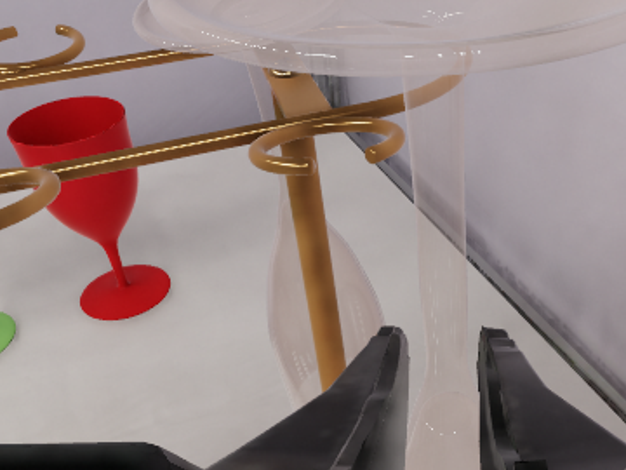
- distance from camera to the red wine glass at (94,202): 619mm
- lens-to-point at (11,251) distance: 791mm
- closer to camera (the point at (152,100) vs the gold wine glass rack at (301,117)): the gold wine glass rack at (301,117)
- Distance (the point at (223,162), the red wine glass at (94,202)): 284mm
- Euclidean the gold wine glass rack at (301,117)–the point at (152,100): 812mm
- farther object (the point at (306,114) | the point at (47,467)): the point at (306,114)
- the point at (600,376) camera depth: 590mm
